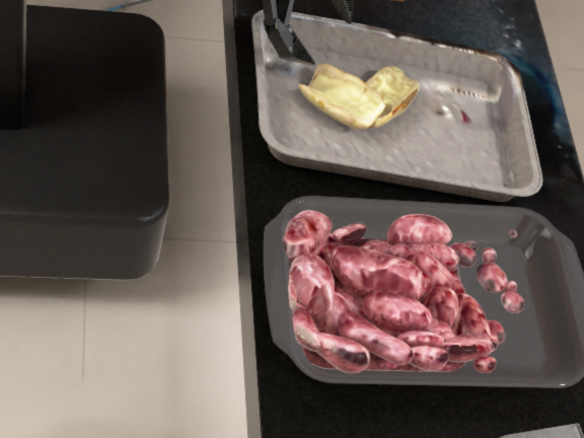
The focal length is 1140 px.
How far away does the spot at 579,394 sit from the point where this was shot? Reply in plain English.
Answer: Roughly 1.47m from the viewpoint.
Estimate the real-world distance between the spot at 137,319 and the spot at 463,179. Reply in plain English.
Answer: That's roughly 1.09m.
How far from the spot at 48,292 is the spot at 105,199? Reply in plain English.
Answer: I'd say 0.34m.
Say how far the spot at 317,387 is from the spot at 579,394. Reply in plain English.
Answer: Estimated: 0.35m.
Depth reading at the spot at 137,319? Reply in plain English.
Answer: Estimated at 2.51m.
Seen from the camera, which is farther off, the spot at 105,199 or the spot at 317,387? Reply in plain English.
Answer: The spot at 105,199 is farther.
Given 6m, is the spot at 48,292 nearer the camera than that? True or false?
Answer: true
